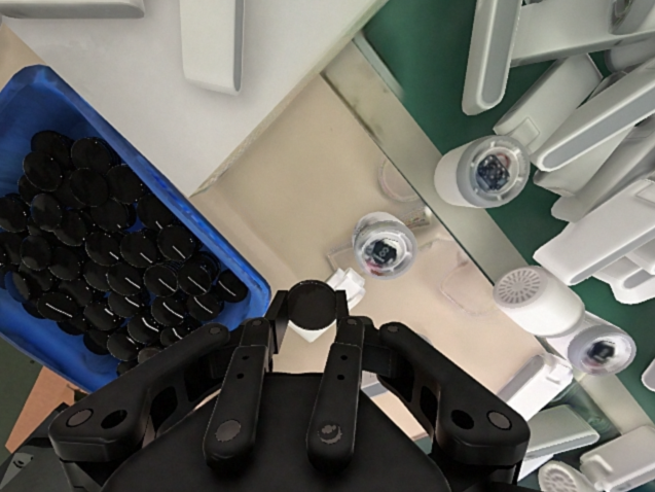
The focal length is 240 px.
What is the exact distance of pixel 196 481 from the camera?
0.057 metres

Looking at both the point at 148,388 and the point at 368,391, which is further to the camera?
the point at 368,391

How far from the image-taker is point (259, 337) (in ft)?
0.346

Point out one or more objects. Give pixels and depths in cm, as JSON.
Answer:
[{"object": "round cover", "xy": [316, 303], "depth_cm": 15.9}, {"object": "white fan", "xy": [212, 34], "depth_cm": 17.2}, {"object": "white gadget", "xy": [584, 254], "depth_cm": 21.2}, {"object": "black cover", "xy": [89, 156], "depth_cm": 23.1}]

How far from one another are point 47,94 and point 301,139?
22.4 cm

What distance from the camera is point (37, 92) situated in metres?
0.211

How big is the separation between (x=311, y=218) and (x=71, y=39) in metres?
0.240

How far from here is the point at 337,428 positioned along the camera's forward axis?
6.2cm

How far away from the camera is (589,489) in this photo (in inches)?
12.56

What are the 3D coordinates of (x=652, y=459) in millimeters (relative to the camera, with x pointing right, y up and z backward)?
(402, -265, -304)

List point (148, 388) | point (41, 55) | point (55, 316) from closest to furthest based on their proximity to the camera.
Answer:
point (148, 388)
point (41, 55)
point (55, 316)

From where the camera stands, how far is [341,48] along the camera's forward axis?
220 millimetres

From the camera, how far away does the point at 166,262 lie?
25.9 cm

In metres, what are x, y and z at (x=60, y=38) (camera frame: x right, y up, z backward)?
(-0.213, 0.164, -0.193)

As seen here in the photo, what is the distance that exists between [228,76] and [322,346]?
11.45 inches

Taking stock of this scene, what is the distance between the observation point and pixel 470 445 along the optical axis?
0.208 feet

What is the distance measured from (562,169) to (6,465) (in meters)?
0.832

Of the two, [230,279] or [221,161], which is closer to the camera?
[221,161]
